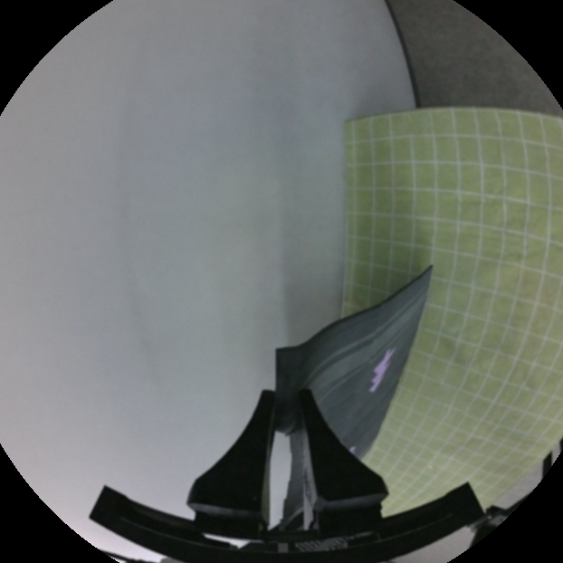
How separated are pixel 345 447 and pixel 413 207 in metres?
0.369

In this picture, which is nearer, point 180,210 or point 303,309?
point 180,210

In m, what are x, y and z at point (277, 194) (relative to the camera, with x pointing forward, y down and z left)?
(0.305, -0.124, 0.006)

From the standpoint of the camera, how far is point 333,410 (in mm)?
206

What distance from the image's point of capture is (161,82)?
158 millimetres

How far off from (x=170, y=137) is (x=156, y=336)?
0.226 meters

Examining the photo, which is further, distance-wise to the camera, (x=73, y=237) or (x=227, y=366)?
(x=227, y=366)

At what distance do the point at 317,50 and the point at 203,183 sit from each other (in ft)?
1.300

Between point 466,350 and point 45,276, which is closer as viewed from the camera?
point 45,276

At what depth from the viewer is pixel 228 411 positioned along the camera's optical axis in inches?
12.68

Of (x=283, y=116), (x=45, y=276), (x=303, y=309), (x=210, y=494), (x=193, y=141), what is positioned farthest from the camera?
(x=303, y=309)

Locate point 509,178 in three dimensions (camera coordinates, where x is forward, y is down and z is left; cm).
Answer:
(18.0, -14.8, -32.9)

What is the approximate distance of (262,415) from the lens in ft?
0.289

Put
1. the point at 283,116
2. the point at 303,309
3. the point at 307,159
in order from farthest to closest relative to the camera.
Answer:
the point at 303,309 > the point at 307,159 > the point at 283,116

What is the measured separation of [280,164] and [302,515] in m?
1.414

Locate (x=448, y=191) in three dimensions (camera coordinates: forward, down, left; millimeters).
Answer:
(264, -140, -260)

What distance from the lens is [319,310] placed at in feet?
1.397

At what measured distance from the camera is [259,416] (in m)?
0.087

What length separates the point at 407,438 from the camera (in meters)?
0.380

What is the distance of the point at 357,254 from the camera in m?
0.424

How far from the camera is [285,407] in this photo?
9.9cm

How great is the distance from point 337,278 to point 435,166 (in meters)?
0.284

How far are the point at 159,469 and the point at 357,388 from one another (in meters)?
0.349
